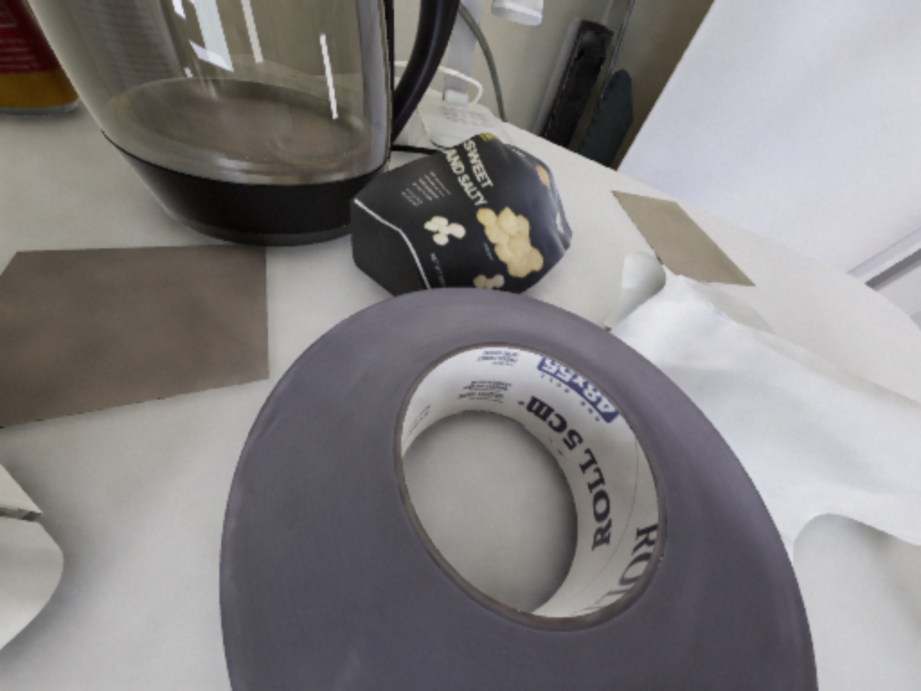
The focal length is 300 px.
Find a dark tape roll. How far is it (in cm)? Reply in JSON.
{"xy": [295, 511], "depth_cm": 6.5}
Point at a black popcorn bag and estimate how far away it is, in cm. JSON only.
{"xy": [493, 224], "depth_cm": 18.0}
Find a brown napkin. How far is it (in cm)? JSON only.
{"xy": [69, 357], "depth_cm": 12.7}
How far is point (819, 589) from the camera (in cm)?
13.4
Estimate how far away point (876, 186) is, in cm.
69.0
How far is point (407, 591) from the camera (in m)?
0.06
